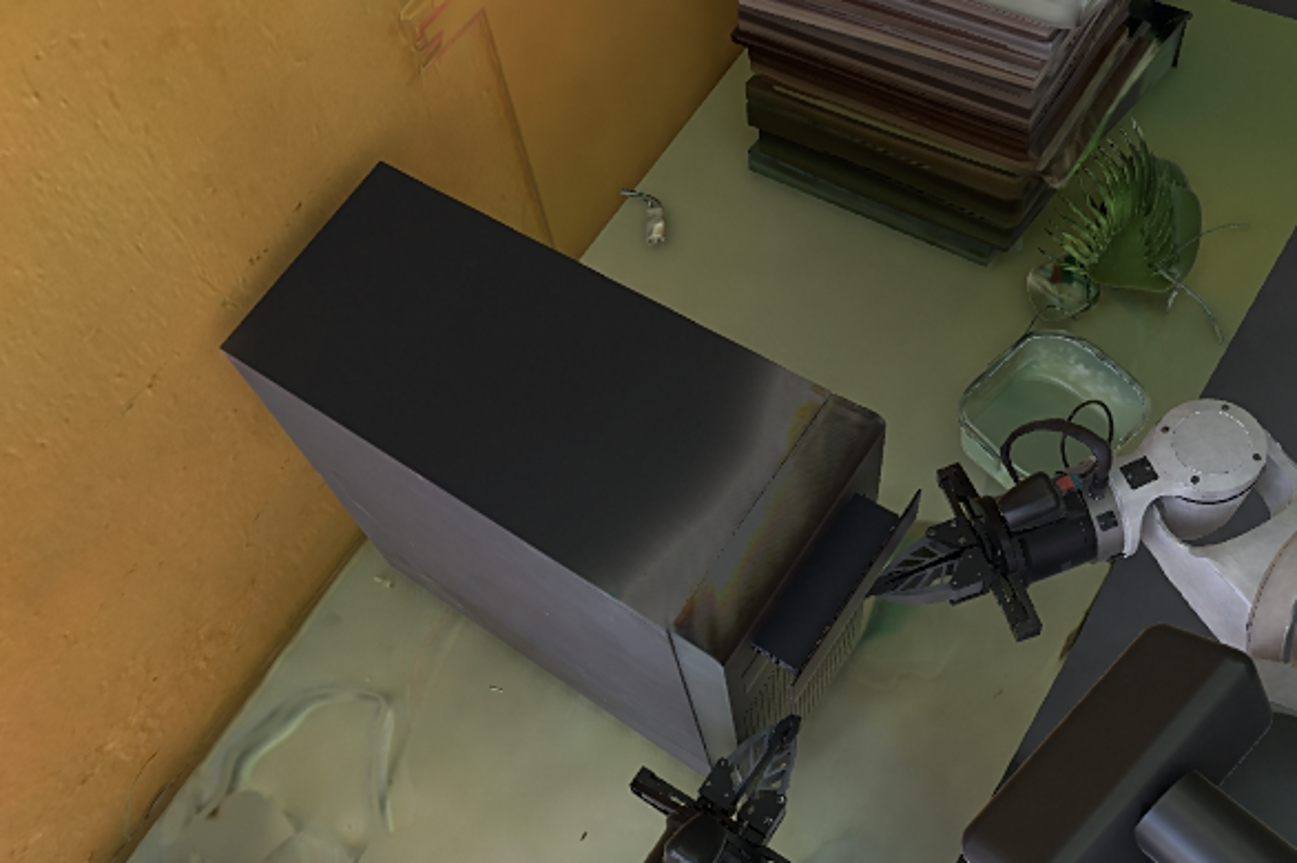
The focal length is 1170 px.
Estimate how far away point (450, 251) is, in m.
0.842
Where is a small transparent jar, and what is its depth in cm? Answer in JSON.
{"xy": [1050, 282], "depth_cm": 113.2}
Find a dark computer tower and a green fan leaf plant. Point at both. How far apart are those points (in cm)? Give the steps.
Dark computer tower: pixel (552, 518), depth ~ 74.5 cm
Green fan leaf plant: pixel (1143, 233), depth ~ 111.7 cm
Difference across the image ~ 62.1 cm
Depth difference = 111.7 - 74.5 = 37.2 cm
Total distance = sqrt(difference across the image**2 + depth difference**2) = sqrt(62.1**2 + 37.2**2) = 72.4 cm
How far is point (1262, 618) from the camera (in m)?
0.576
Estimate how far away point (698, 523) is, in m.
0.726
